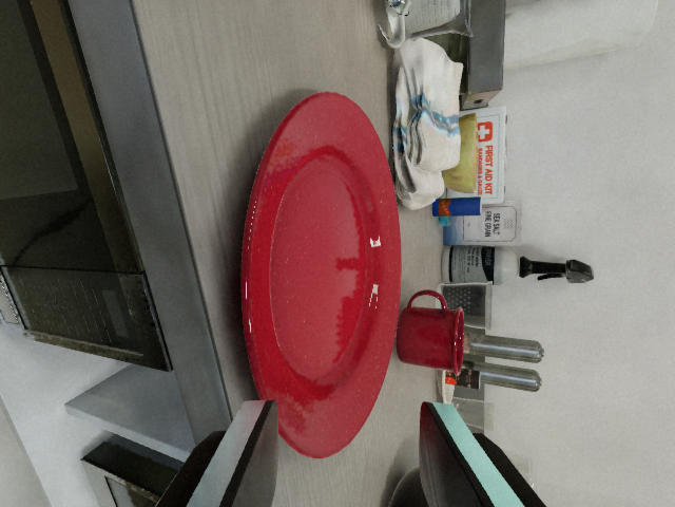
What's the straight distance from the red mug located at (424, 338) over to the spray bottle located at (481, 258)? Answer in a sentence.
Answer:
A straight line from the red mug located at (424, 338) to the spray bottle located at (481, 258) would be 40.4 cm long.
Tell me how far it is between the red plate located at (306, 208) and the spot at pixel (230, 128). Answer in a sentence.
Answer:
The real-world distance between the red plate located at (306, 208) and the spot at pixel (230, 128) is approximately 7.9 cm.
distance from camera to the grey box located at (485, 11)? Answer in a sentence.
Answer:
The grey box located at (485, 11) sits 46.6 cm from the camera.
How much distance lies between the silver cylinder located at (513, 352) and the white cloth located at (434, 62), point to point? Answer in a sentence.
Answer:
A string stretched from the silver cylinder located at (513, 352) to the white cloth located at (434, 62) would measure 65.8 cm.
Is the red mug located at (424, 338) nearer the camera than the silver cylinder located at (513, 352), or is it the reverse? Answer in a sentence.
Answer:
For the red mug located at (424, 338) versus the silver cylinder located at (513, 352), closer to the camera is the red mug.
